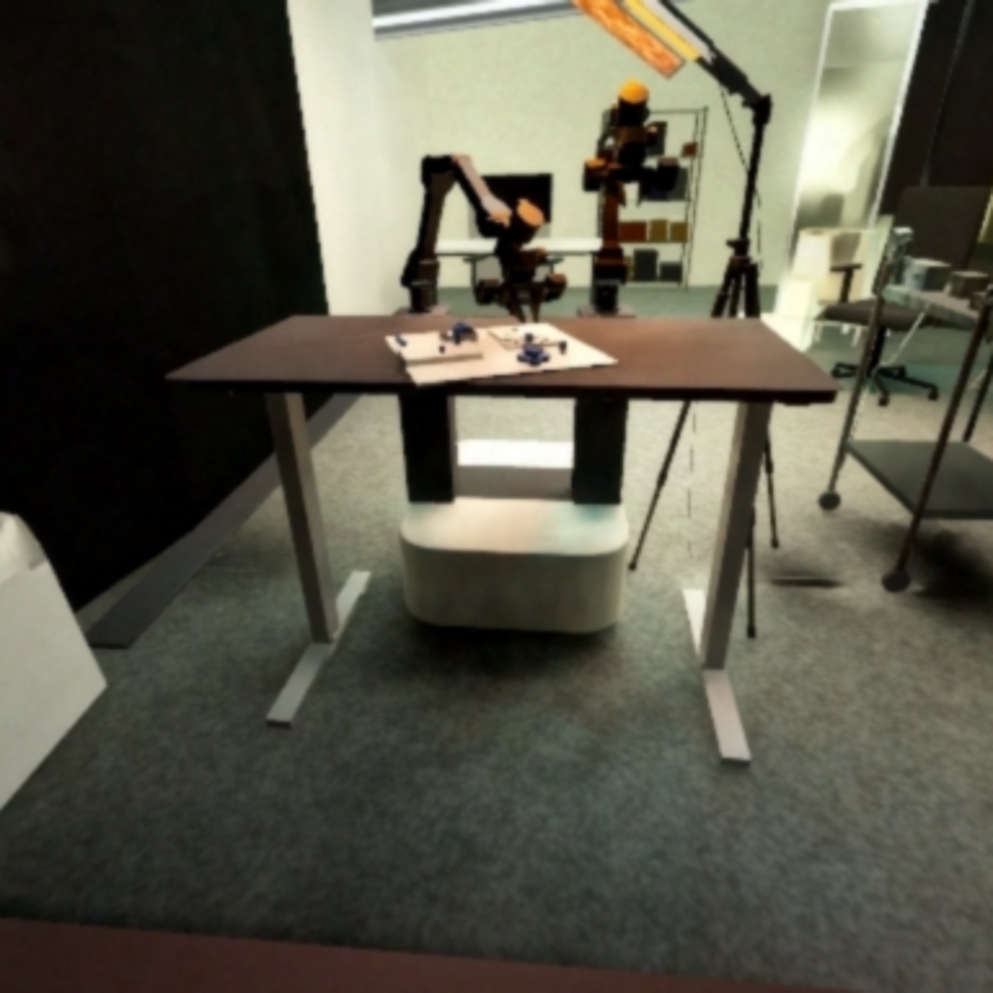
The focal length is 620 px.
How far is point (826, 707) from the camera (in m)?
1.534
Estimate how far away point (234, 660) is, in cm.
172.1
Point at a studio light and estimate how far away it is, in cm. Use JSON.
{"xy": [691, 32], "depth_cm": 124.2}
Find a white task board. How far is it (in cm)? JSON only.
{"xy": [469, 358], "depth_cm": 118.9}
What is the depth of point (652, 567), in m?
2.096
